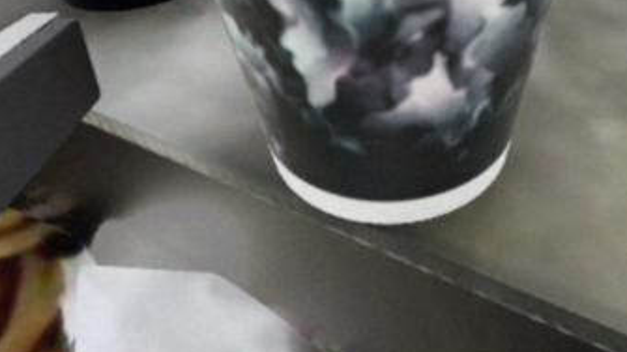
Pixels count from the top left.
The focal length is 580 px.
Query: is the camera less than 40 millimeters away from the surface at (x=14, y=51)
(Y/N)
Result: N
Query: 39 millimeters — is the surface at (x=276, y=29) closer than that to the camera? (Y/N)
Result: N
Query: What's the camera depth reading for the surface at (x=212, y=334)?
Result: 380 millimeters
Query: i need the depth for the surface at (x=498, y=88)
Result: 102 millimeters
Query: Would you say the surface at (x=463, y=14) or the surface at (x=403, y=137) is farther from the camera?
Result: the surface at (x=403, y=137)
Query: Depth of the surface at (x=60, y=30) from the viewer?
Result: 78 millimeters
